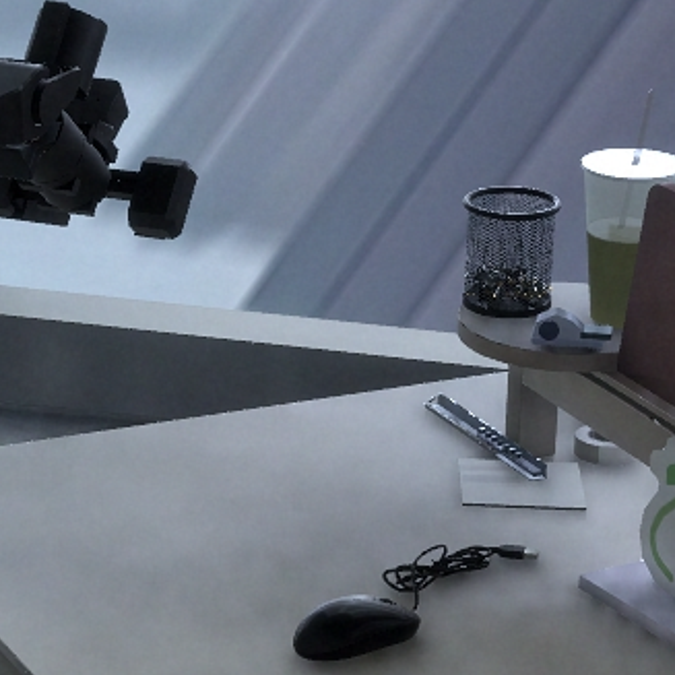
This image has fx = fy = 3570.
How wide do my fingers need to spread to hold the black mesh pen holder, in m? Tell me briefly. It's about 0.07 metres across.
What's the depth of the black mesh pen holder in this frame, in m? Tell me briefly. Approximately 3.17 metres.
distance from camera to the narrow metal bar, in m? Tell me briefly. Around 3.30 metres.
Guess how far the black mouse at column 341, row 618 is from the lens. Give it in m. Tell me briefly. I'd estimate 2.87 metres.
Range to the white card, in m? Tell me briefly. The white card sits about 3.22 metres away.
